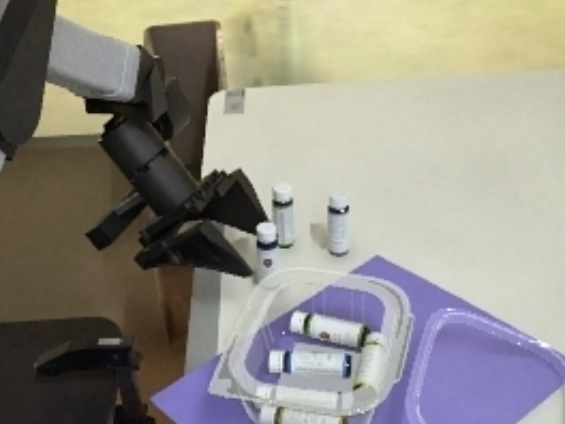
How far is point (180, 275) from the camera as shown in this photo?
189.1 centimetres

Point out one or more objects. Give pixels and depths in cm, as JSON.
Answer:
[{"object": "blue banded bottle", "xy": [300, 365], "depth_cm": 89.4}]

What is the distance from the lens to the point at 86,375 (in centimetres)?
90.3

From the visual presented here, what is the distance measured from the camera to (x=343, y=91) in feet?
4.64

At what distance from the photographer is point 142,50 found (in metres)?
0.91

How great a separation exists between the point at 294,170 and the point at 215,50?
51.50 inches

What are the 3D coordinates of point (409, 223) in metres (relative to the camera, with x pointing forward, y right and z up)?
(1.122, 0.149, -0.015)

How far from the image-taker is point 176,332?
1.99m

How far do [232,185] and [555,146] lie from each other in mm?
470

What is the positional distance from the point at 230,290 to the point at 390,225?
0.22m

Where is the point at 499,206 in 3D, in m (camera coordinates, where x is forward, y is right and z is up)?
(1.144, 0.257, 0.005)

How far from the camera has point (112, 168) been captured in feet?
8.77

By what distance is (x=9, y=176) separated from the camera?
8.731 ft

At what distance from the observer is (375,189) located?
1187mm
